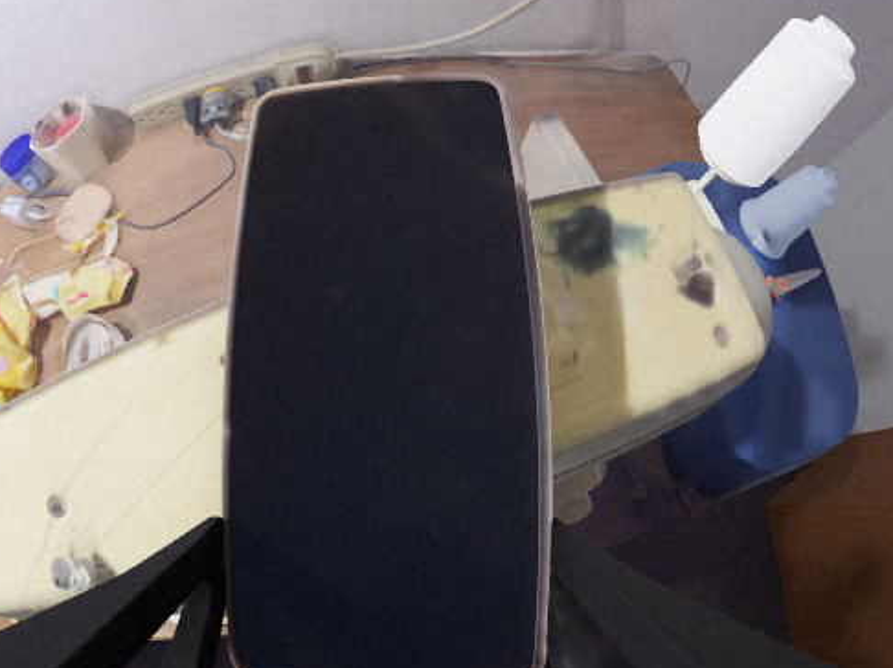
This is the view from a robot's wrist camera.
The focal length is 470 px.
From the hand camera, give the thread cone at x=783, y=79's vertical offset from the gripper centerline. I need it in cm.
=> up: 14.9
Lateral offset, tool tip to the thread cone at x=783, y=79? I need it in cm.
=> right: 17.9
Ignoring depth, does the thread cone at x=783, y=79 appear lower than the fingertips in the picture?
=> no
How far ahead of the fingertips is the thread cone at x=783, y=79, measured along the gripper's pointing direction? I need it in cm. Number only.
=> 9.1
